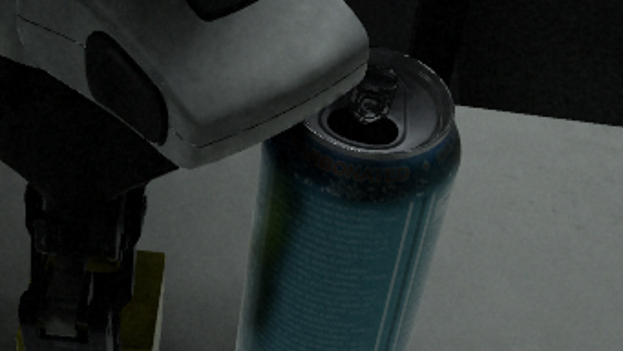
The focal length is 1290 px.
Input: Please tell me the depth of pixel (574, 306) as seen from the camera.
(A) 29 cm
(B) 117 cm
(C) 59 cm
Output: (C)
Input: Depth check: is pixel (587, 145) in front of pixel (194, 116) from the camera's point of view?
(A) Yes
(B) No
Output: (B)
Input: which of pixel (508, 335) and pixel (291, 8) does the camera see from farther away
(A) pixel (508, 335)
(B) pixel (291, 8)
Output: (A)
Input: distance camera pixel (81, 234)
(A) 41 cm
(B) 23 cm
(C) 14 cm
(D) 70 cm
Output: (A)
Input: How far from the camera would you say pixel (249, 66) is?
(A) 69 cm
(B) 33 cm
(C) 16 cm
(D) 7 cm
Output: (B)
